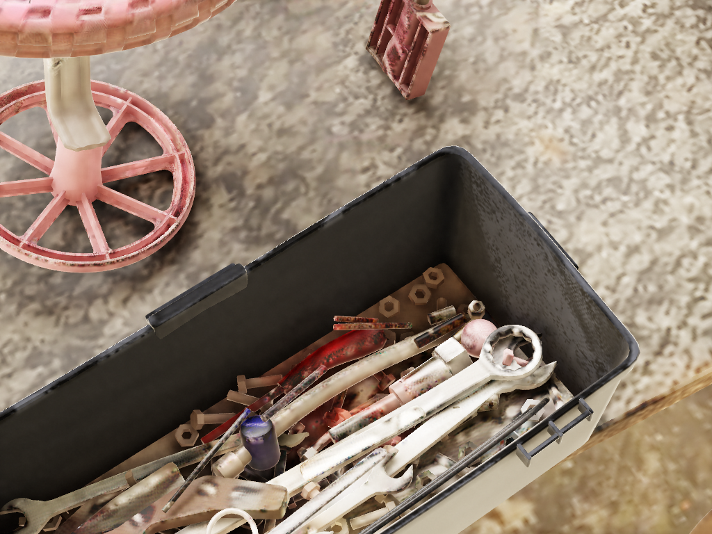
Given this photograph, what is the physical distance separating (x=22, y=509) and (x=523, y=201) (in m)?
0.328

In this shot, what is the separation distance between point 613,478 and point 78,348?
2.888 feet

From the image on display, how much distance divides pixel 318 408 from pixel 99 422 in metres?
0.111

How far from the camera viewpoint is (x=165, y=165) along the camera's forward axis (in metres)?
0.875

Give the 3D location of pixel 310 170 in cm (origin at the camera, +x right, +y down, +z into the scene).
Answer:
(-2.6, -5.6, 87.8)

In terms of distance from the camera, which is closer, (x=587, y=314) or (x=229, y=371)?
(x=587, y=314)

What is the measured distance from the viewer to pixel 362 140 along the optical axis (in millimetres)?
889

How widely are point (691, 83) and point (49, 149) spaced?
384 mm

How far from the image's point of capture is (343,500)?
0.722 metres

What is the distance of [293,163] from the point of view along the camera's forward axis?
0.881 m

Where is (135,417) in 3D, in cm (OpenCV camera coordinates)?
(-11.0, 7.5, 75.4)

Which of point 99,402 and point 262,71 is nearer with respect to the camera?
point 99,402

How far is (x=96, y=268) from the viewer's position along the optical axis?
81.8 cm

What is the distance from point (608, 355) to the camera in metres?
0.731

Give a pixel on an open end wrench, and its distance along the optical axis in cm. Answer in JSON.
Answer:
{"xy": [354, 498], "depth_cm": 72.3}

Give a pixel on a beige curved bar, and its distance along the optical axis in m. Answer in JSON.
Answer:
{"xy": [314, 399], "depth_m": 0.755}

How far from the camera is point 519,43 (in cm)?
92.5

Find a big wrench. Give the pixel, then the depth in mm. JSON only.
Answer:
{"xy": [442, 422], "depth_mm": 748}

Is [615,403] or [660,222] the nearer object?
[615,403]

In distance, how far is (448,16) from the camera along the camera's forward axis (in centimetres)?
93.7
